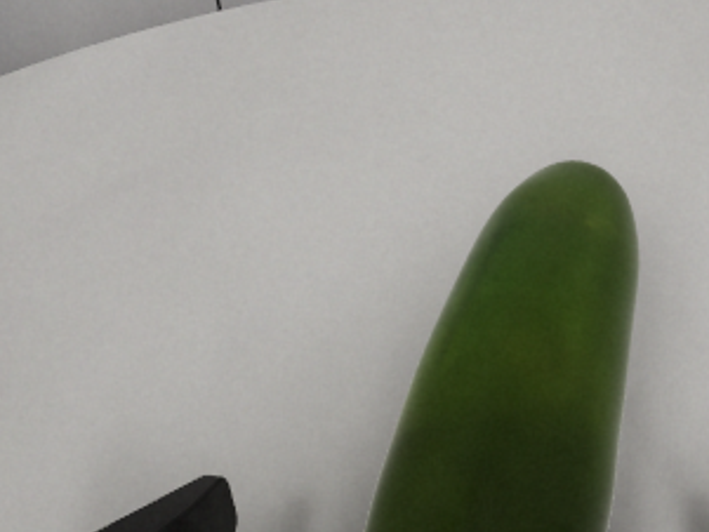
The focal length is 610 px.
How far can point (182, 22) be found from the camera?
0.390 m

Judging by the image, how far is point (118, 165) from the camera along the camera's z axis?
26.5 cm

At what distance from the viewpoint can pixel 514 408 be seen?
10.0 centimetres

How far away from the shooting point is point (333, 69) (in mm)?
294

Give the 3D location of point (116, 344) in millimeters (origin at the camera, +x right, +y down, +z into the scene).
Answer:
(-77, 24, 187)

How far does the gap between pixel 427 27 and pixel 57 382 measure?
25.2 centimetres

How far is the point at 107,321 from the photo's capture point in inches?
7.71

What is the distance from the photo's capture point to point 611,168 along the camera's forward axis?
207 millimetres

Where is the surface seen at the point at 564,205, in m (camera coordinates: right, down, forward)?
(0.048, -0.014, 0.135)

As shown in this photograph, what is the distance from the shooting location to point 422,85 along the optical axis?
26.8cm

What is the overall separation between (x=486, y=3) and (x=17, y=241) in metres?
0.278

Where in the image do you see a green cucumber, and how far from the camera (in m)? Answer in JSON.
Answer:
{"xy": [517, 455], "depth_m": 0.095}

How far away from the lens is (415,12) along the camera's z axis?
334mm

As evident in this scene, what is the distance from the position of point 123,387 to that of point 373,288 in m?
0.082

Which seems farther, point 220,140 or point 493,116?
point 220,140

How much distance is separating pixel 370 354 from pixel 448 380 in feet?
0.201

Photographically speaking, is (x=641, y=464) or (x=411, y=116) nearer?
(x=641, y=464)

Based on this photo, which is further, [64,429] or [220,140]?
[220,140]
